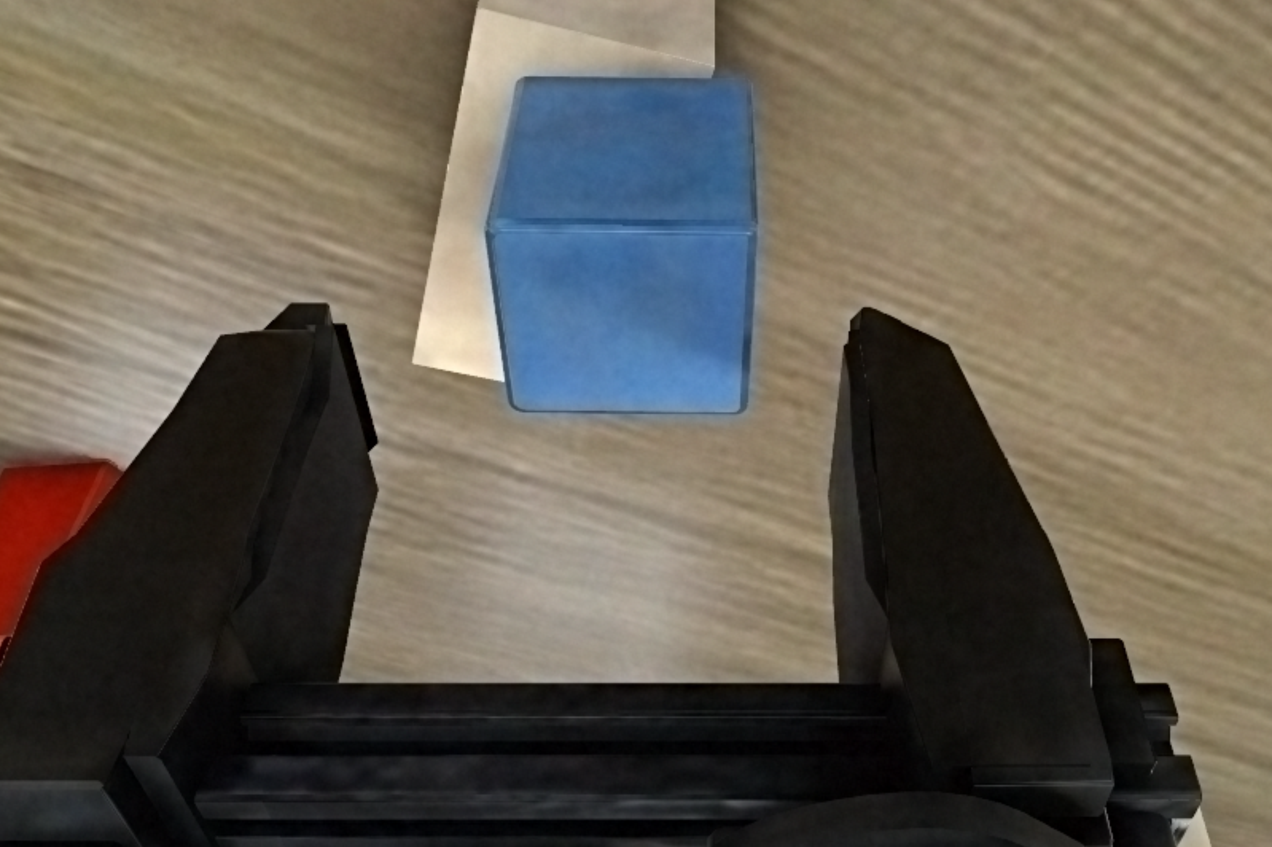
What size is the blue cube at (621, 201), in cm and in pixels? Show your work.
True size ≈ 4.1 cm
Edge pixels: (619, 413), (623, 78)
Size in pixels = √((623 - 619)² + (413 - 78)²) = 335 px
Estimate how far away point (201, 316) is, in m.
0.22
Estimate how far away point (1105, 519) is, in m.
0.26
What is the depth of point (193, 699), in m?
0.09
